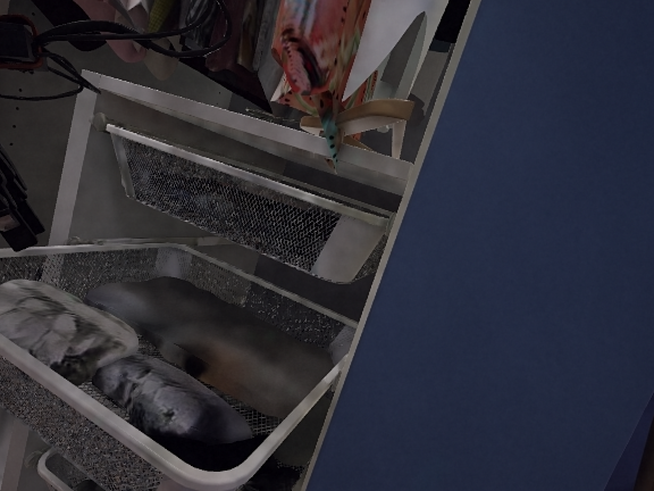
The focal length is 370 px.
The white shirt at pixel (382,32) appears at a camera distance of 274 mm.
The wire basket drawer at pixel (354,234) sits 416 mm from the camera.
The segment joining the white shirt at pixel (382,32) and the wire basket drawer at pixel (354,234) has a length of 202 mm.
